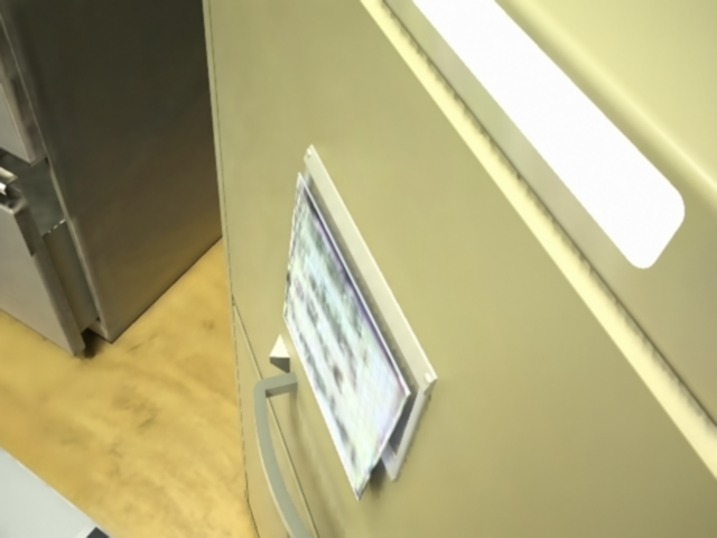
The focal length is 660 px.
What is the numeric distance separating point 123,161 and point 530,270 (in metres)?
0.74

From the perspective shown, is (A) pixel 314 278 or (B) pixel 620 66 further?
(A) pixel 314 278

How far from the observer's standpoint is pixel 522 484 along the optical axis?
0.418ft

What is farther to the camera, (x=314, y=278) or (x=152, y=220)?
(x=152, y=220)

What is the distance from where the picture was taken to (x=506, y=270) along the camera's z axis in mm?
114

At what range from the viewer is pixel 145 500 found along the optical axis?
800 millimetres

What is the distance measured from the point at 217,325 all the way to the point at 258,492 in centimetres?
38.2

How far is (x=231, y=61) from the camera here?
28.3 cm

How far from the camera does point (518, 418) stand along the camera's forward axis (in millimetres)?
123

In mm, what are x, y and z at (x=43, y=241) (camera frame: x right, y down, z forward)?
(-343, -30, 718)

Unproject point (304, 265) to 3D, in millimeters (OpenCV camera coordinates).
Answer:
(-18, -1, 224)

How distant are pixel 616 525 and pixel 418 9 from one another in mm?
94

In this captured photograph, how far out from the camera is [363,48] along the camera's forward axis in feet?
0.49

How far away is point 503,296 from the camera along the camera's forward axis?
0.385 ft

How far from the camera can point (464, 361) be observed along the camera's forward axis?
0.455 feet

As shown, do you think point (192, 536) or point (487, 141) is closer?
point (487, 141)

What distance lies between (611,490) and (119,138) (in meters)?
0.74
